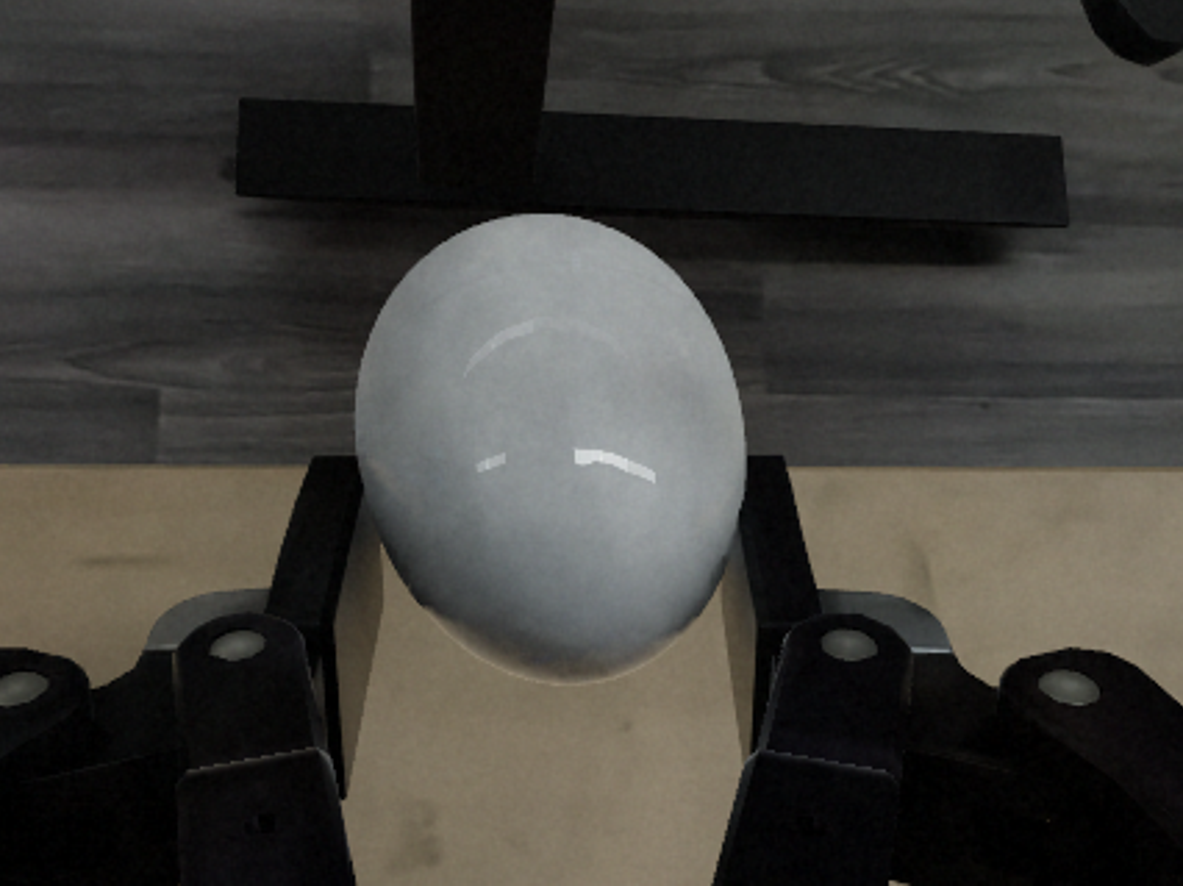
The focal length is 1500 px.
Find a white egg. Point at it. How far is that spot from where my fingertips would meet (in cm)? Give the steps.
Where the fingertips would meet: at (551, 520), depth ~ 18.4 cm
White egg: at (506, 487), depth ~ 14.9 cm
Forward = object depth - fingertip depth = 14.9 - 18.4 = -3.5 cm
Right of the fingertips ~ -0.4 cm
Down from the fingertips ~ -0.6 cm
Straight-line distance = sqrt(forward**2 + right**2 + down**2) = sqrt((-3.5)**2 + (-0.4)**2 + (-0.6)**2) = 3.6 cm
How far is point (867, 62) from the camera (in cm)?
133.5
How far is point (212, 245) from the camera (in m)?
1.24
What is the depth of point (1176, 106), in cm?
135.3
